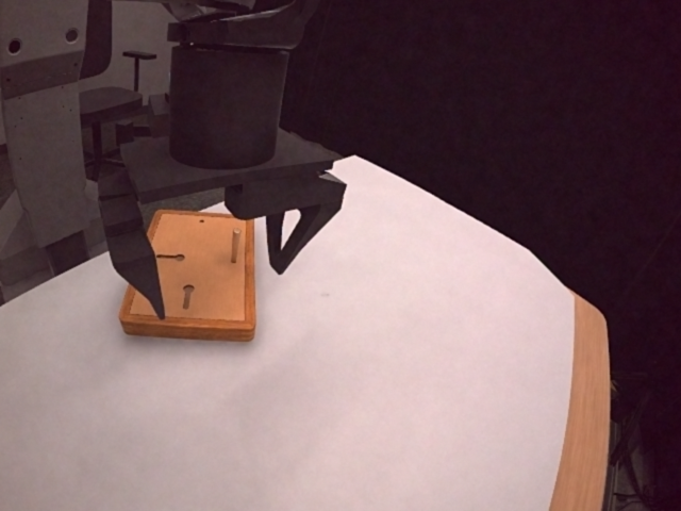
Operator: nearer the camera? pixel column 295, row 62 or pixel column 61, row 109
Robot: pixel column 61, row 109
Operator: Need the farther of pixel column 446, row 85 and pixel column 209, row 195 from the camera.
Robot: pixel column 209, row 195
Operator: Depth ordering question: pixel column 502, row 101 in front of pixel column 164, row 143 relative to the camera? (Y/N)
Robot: N
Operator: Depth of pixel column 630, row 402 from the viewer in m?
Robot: about 1.05 m
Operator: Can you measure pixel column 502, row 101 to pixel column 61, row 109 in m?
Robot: about 1.64 m
